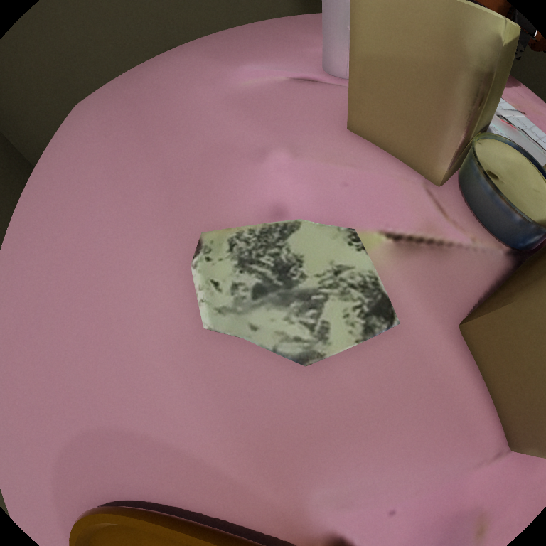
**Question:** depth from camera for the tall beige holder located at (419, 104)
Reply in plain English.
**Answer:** That's 0.09 metres.

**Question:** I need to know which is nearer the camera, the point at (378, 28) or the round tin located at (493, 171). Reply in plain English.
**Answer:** The nearer one is the point at (378, 28).

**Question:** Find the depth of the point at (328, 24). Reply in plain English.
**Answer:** The depth is 0.14 metres.

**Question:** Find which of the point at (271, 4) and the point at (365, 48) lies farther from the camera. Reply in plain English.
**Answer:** The point at (271, 4) lies farther out.

